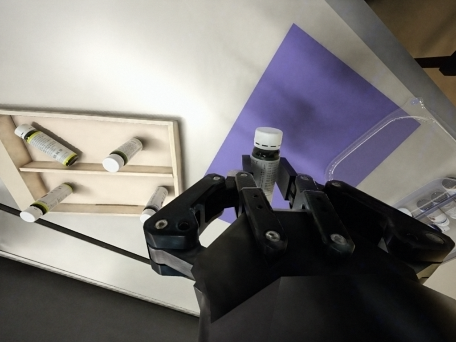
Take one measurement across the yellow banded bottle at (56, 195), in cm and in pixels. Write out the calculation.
Real size ≈ 6.0 cm
Endpoints: (39, 208), (70, 186)
Apparent size = √((70 - 39)² + (208 - 186)²) = 38 px
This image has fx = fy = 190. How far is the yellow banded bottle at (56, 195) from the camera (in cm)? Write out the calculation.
Depth = focal length × real size / apparent size = 190 × 6.0 / 38 = 30.0 cm
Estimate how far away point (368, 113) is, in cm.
28.6
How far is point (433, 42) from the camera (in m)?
0.847
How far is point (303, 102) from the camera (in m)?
0.277
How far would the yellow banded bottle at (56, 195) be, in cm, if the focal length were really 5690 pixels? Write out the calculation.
Depth = focal length × real size / apparent size = 5690 × 6.0 / 38 = 898.4 cm
